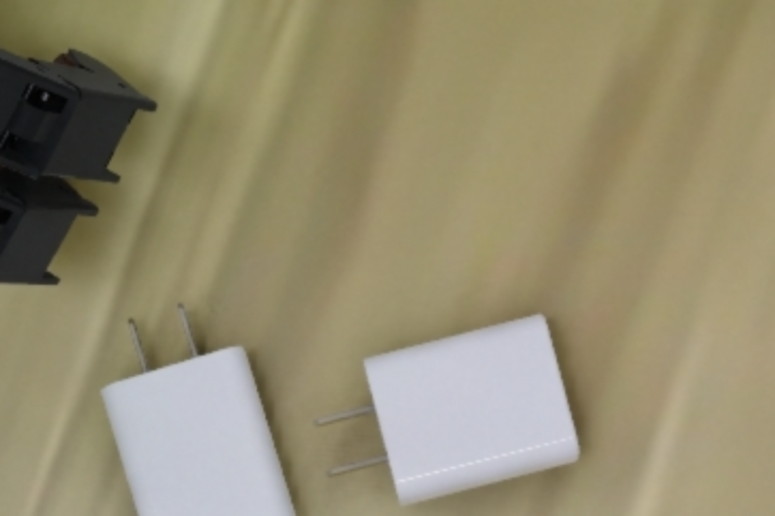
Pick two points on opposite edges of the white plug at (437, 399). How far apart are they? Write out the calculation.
Real size ≈ 3.6 cm
Edge pixels: (423, 344), (460, 490)
Size in pixels = √((460 − 423)² + (490 − 344)²) = 151 px
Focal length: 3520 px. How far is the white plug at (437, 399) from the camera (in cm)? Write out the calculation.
Depth = focal length × real size ÷ size in pixels = 3520 × 3.6 ÷ 151 = 83.9 cm
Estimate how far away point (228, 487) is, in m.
0.852
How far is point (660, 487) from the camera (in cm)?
87.5
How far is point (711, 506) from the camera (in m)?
0.874
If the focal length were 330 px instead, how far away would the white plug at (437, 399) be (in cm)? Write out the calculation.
Depth = focal length × real size ÷ size in pixels = 330 × 3.6 ÷ 151 = 7.9 cm
